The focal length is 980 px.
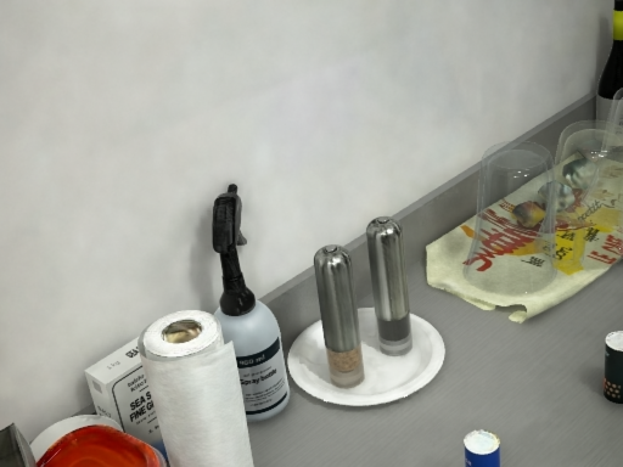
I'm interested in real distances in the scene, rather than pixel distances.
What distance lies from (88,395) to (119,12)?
0.478 m

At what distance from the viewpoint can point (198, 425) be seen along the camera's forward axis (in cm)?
105.0

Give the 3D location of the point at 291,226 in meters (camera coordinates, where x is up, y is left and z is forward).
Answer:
(0.010, 0.029, 1.412)

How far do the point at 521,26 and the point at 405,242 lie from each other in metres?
0.428

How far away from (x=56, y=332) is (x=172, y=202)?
21.5 centimetres

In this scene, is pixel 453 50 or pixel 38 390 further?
pixel 453 50

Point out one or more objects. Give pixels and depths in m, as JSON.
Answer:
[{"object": "white paper towel roll", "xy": [189, 354], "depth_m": 1.038}, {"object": "pale yellow printed sheet", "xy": [450, 252], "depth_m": 1.620}]

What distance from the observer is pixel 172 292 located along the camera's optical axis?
50.69 inches

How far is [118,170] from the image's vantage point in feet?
3.839

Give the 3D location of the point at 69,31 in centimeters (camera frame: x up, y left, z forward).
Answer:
(22.1, 26.3, 107.0)

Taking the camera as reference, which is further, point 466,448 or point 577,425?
point 577,425

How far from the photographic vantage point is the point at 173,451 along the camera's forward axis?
42.45 inches

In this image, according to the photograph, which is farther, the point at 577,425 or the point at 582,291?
the point at 582,291

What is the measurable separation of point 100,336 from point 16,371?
115 mm

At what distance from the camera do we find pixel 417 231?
63.03 inches

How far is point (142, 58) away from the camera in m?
1.148

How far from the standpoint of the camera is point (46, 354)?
46.28 inches

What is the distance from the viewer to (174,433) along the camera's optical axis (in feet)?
3.474
